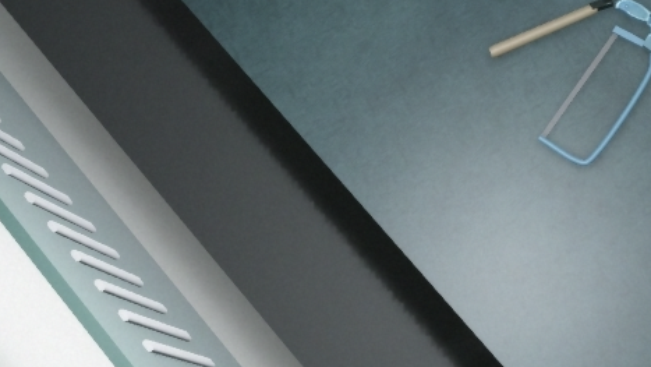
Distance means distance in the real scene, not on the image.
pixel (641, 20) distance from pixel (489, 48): 1 ft
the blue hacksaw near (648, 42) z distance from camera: 9 ft
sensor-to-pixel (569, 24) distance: 9 ft
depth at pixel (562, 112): 9 ft
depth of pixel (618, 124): 9 ft
